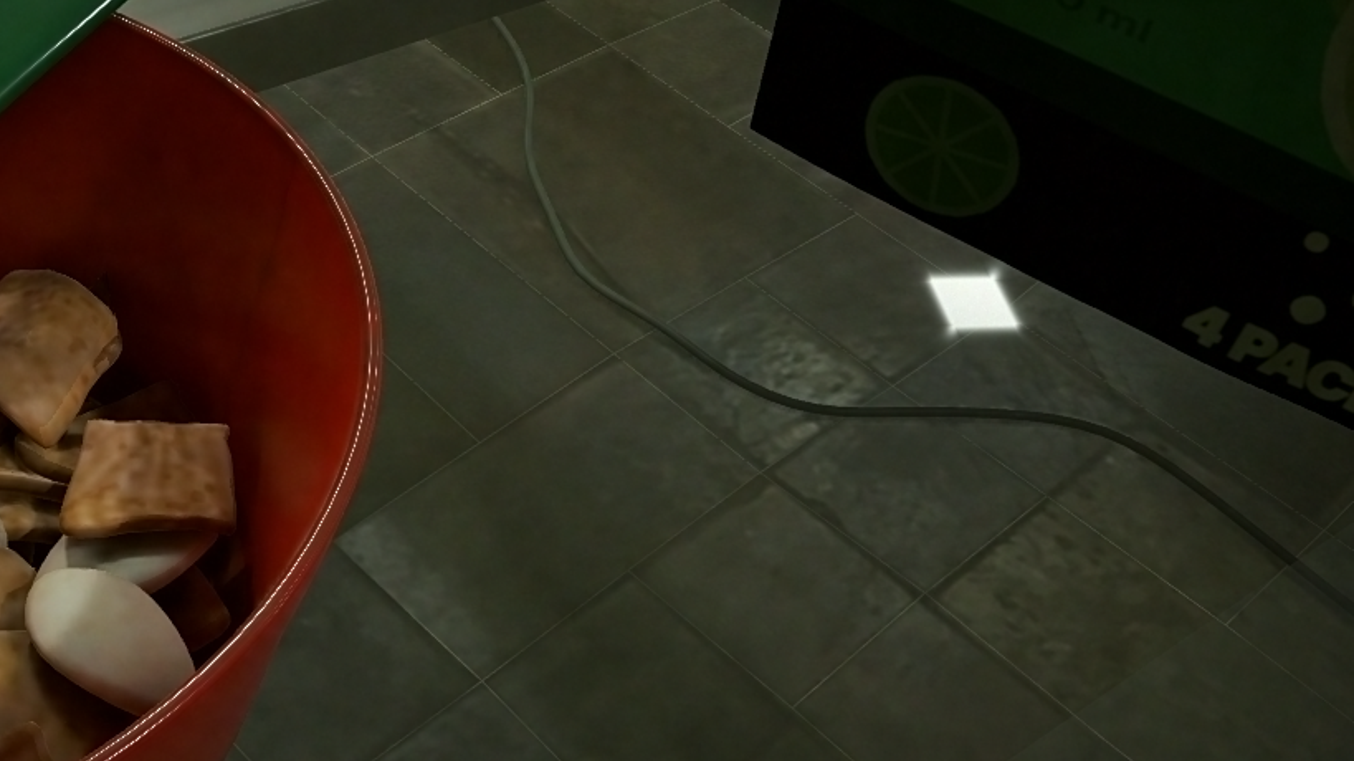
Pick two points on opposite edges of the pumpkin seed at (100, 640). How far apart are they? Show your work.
True span: about 1.2 cm
Edges: (66, 676), (146, 595)
Span in the image = sqrt((146 - 66)^2 + (676 - 595)^2) = 114 px
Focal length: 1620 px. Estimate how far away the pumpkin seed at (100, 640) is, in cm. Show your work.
Distance from the camera = focal length * true span / span in the image = 1620 * 1.2 / 114 = 17.1 cm
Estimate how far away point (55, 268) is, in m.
0.201
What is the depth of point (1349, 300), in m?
0.216
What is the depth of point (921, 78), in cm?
23.5
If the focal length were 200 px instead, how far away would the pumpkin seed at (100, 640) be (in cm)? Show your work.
Distance from the camera = focal length * true span / span in the image = 200 * 1.2 / 114 = 2.1 cm
